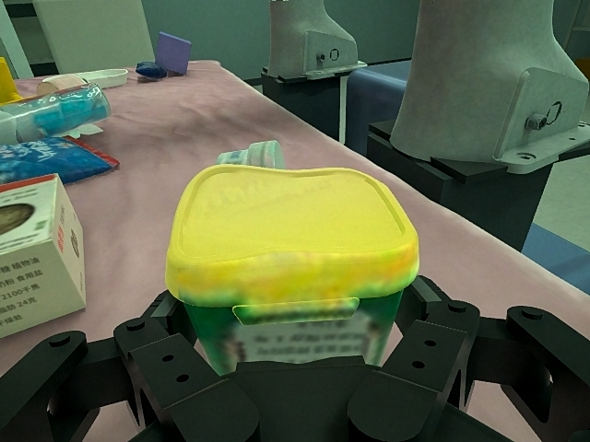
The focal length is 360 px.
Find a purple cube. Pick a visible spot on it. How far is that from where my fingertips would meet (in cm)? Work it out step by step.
Where the fingertips would meet: pixel (295, 288), depth ≈ 15.3 cm
Purple cube: pixel (177, 50), depth ≈ 81.7 cm
Ahead = object depth - fingertip depth = 81.7 - 15.3 = 66.4 cm
Right of the fingertips ≈ -27.0 cm
Down from the fingertips ≈ -42.2 cm
Straight-line distance = √(ahead² + right² + down²) = √(66.4² + (-27.0)² + (-42.2)²) = 83.2 cm
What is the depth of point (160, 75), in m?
0.81
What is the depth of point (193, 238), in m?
0.12
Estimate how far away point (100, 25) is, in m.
1.41
